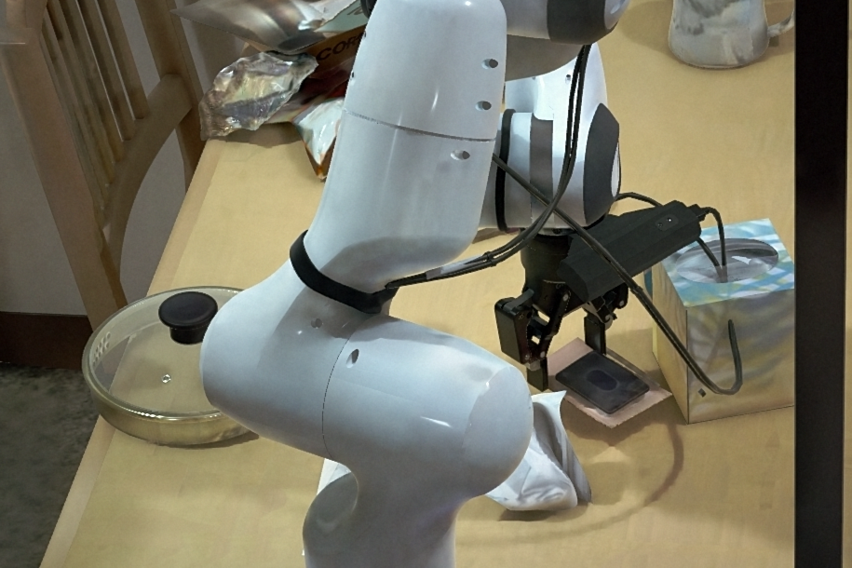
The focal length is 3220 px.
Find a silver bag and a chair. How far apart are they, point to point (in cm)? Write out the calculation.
Silver bag: pixel (244, 102), depth ≈ 329.2 cm
Chair: pixel (76, 147), depth ≈ 351.8 cm
Gap in the image plane ≈ 20.3 cm
Depth gap = 351.8 - 329.2 = 22.6 cm
Total distance = √(gap in the image plane² + depth gap²) = √(20.3² + 22.6²) = 30.4 cm
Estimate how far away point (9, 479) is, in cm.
337.5
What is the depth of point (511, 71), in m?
2.486
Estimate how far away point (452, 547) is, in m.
2.346
